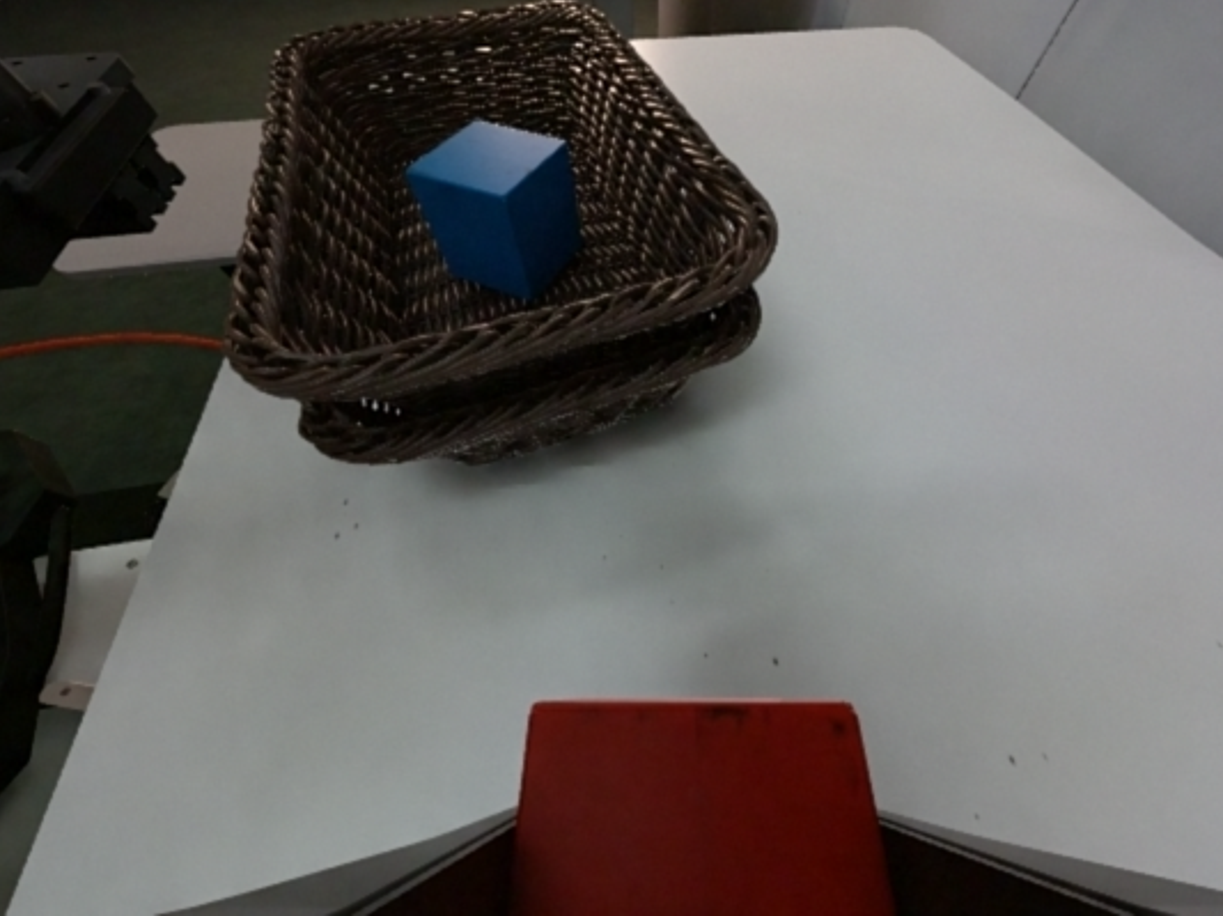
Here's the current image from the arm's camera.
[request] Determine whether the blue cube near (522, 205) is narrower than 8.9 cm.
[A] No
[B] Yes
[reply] [B]
